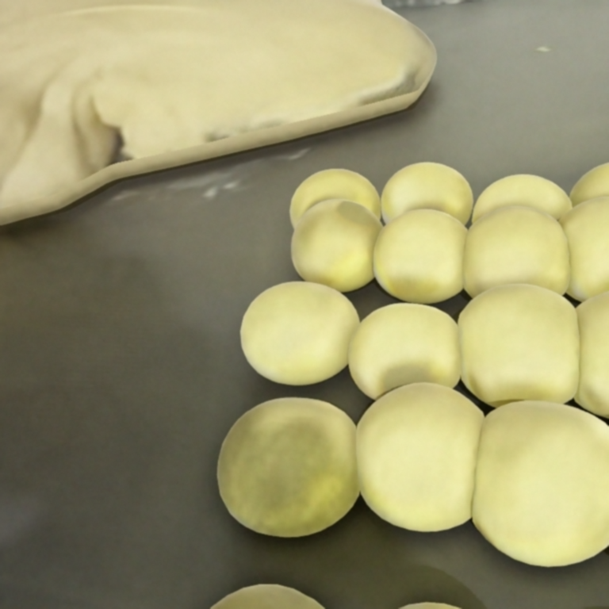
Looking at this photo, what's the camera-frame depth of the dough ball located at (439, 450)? 11.7 centimetres
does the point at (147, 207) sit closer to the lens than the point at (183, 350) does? no
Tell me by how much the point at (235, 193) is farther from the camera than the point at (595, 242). 11.2 centimetres
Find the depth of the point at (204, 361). 18.7 centimetres
